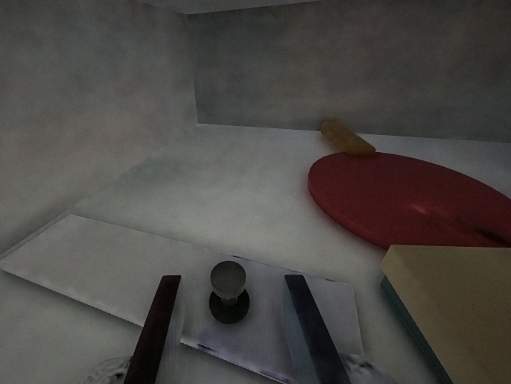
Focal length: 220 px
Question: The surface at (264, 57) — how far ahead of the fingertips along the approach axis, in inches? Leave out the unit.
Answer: 12

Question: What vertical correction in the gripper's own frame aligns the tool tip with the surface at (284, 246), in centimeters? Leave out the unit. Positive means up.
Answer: -2

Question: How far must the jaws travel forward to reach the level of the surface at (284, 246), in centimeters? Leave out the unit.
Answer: 6

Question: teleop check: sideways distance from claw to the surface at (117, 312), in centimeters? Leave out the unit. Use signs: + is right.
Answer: -6

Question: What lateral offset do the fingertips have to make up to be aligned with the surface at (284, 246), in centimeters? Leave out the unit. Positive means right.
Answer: +4

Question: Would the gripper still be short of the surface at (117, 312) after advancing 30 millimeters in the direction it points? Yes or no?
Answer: No

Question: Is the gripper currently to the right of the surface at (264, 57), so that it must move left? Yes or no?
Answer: No

